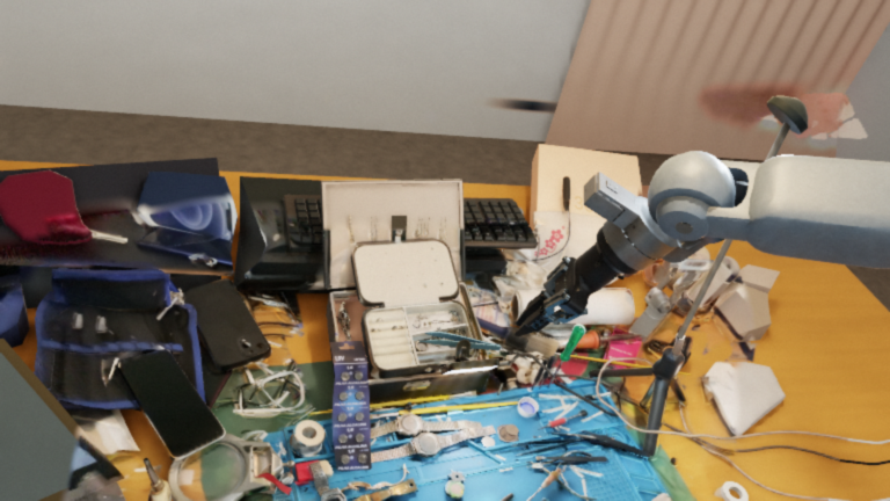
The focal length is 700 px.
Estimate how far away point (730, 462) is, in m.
1.07
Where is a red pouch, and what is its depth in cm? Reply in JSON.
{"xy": [45, 200], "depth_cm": 102.4}
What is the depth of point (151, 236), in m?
1.07
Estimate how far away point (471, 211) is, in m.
1.24
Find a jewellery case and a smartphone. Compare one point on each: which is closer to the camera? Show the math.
Jewellery case: pixel (416, 277), depth ≈ 107.0 cm
Smartphone: pixel (159, 389), depth ≈ 91.8 cm
Depths: 91.8 < 107.0
Answer: smartphone
